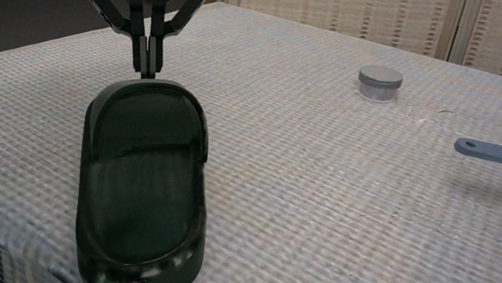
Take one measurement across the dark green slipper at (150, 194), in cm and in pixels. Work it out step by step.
Actual size ~ 9.1 cm
Edges: (78, 194), (205, 195)
Size in the image = sqrt((205 - 78)**2 + (195 - 194)**2) = 127 px
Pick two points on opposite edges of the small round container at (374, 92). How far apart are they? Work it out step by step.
Actual size ~ 5.3 cm
Edges: (357, 89), (395, 97)
Size in the image = sqrt((395 - 357)**2 + (97 - 89)**2) = 39 px
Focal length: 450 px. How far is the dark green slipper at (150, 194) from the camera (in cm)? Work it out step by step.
Distance from the camera = focal length * actual size / size in the image = 450 * 9.1 / 127 = 32.2 cm
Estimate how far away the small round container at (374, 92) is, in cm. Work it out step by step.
Distance from the camera = focal length * actual size / size in the image = 450 * 5.3 / 39 = 61.2 cm
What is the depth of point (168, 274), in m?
0.278
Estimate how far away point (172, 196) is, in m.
0.345
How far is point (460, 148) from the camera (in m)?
0.425
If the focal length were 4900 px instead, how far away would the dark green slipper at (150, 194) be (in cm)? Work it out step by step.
Distance from the camera = focal length * actual size / size in the image = 4900 * 9.1 / 127 = 351.1 cm
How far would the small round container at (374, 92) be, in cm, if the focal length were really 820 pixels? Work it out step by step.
Distance from the camera = focal length * actual size / size in the image = 820 * 5.3 / 39 = 111.4 cm
